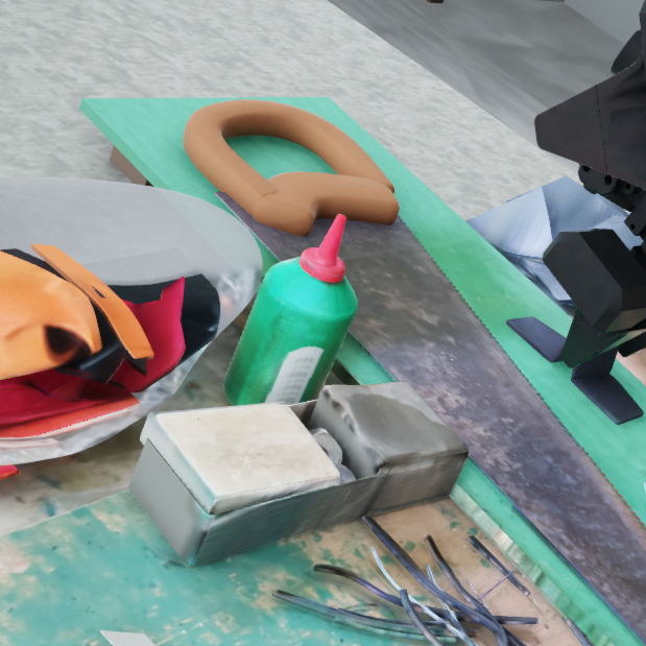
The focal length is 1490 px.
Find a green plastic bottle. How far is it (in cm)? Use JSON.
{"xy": [265, 354], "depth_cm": 80.5}
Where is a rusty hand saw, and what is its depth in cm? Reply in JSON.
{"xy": [597, 530], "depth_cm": 81.6}
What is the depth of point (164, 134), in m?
1.006
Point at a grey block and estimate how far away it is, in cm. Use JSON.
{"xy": [387, 412], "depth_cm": 77.5}
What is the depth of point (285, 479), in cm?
69.7
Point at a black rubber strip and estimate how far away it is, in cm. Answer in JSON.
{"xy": [611, 391], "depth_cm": 96.0}
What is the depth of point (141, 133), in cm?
99.3
